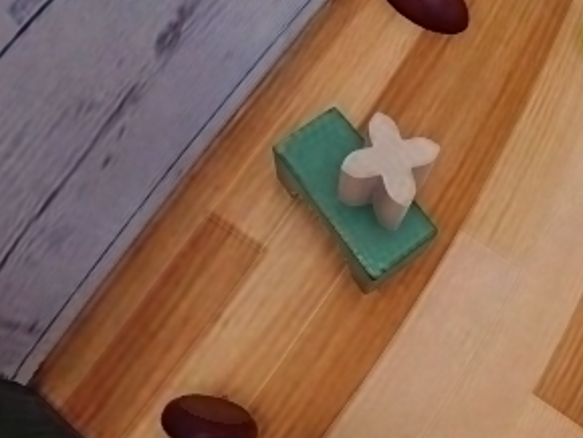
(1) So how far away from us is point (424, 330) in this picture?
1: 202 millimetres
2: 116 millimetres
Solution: 1
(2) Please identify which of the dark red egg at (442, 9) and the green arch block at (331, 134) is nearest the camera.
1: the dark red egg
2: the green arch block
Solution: 2
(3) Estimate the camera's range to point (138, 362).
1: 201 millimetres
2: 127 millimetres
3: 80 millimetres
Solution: 1
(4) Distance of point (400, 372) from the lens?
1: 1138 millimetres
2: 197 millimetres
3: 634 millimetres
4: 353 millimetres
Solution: 2
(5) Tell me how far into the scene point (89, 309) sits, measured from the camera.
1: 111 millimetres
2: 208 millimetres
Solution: 2
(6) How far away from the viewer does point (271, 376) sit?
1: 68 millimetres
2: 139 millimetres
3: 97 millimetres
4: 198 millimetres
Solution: 4
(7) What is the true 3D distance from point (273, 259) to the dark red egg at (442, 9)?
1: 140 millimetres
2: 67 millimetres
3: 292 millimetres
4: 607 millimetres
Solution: 1
